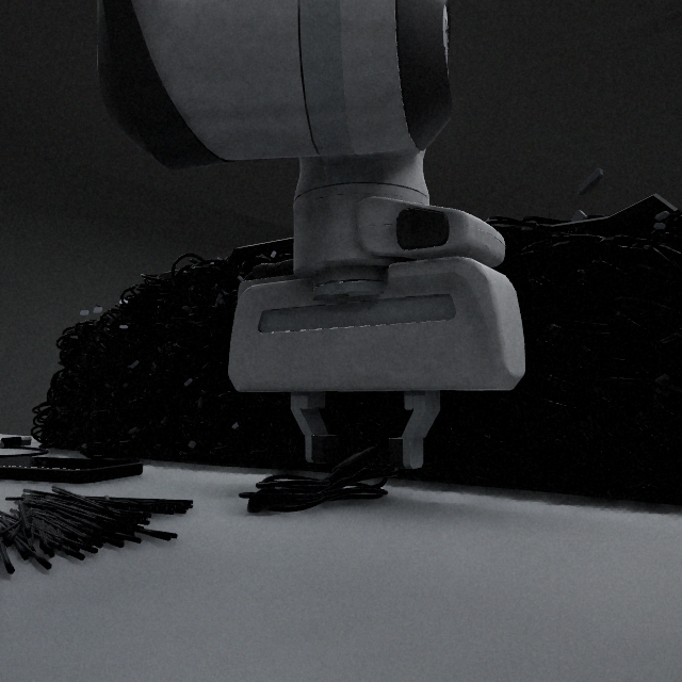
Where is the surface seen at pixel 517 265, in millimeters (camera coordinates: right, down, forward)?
(122, -52, 448)

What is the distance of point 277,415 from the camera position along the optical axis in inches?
21.84

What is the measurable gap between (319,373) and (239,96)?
173mm

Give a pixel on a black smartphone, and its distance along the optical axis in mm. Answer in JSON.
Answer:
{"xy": [61, 473], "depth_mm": 463}

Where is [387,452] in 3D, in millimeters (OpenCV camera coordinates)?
(34, 81, 472)

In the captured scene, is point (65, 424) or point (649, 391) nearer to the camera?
point (649, 391)

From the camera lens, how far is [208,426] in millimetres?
565

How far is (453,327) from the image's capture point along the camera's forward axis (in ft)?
1.190

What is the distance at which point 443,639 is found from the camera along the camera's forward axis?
164 millimetres

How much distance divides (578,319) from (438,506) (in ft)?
0.496

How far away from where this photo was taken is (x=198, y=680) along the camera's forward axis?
0.140 m

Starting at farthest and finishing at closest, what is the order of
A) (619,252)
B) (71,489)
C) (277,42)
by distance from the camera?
1. (71,489)
2. (619,252)
3. (277,42)

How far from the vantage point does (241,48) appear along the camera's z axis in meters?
0.300

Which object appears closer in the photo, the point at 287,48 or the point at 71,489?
the point at 287,48

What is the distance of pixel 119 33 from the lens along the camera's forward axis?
0.997 feet

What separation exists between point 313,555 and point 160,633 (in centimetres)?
9.1

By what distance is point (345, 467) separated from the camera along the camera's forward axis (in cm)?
37.2

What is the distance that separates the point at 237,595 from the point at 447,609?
0.065m
